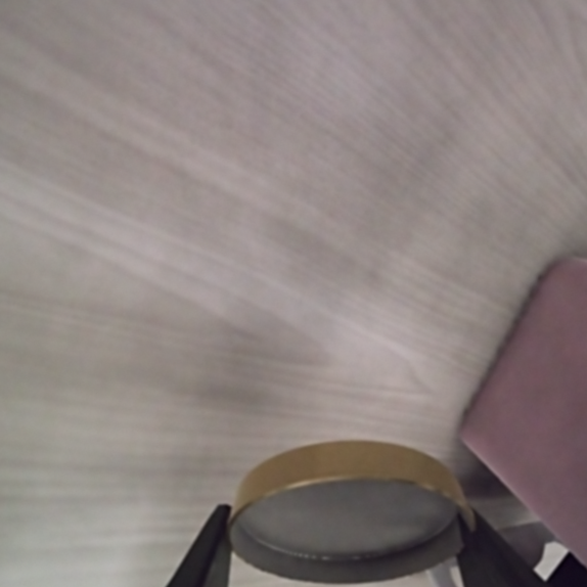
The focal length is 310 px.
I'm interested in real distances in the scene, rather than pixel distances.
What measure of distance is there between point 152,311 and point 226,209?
4.9cm

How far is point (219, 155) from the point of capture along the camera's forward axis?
0.109 metres

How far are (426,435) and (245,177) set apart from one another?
204 millimetres

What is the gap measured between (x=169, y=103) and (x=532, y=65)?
162 millimetres

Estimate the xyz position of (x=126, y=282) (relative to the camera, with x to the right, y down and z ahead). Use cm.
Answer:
(-6.1, -0.4, 11.5)

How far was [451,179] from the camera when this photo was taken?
143 mm

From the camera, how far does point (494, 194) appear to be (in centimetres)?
15.5

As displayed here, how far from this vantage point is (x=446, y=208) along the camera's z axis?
0.487 feet

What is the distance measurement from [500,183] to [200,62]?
0.149 m

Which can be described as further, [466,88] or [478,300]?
[478,300]

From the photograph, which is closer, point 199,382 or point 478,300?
point 199,382

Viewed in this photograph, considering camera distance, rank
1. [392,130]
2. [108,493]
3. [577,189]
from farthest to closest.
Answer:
[577,189] > [108,493] > [392,130]

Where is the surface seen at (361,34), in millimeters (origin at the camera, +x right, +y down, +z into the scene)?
(25, -95, 108)

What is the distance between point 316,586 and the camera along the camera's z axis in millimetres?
234

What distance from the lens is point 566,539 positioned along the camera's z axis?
0.513 feet

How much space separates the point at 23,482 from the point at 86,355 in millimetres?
62

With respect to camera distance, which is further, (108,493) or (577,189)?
(577,189)

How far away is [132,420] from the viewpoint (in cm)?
13.7

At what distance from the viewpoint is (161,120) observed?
0.329 feet

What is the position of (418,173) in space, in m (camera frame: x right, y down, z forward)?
(0.058, -0.055, 0.136)

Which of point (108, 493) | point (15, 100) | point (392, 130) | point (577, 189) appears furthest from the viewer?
point (577, 189)

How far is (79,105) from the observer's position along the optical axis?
93 mm

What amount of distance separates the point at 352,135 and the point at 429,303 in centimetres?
9.8
